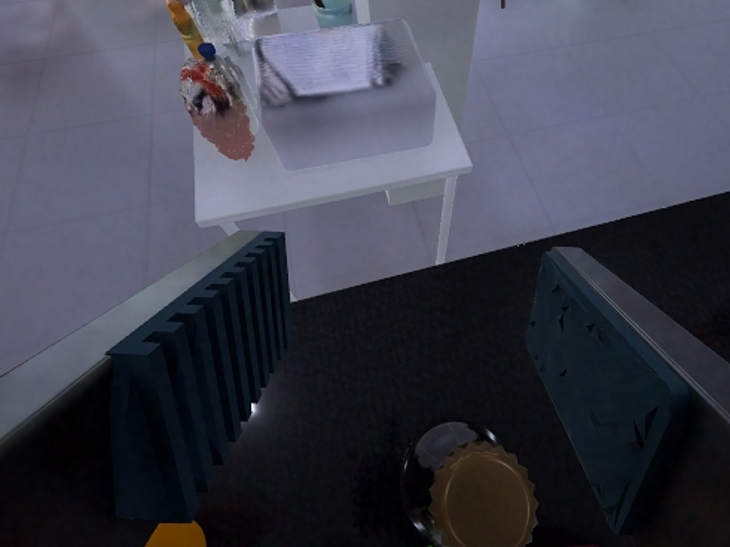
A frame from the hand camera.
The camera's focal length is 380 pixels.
- sensor-to-point column 115, row 433 distance (centimeters): 4.1
- true distance point column 525, row 538 to point column 503, row 531 (centimeters): 0.6
- measured depth of point column 503, row 531 (centimeters): 9.6
- point column 454, row 483 z distance from camera (centimeters): 10.2
- nearer to lens (point column 525, row 538 / point column 674, row 491): point column 674, row 491
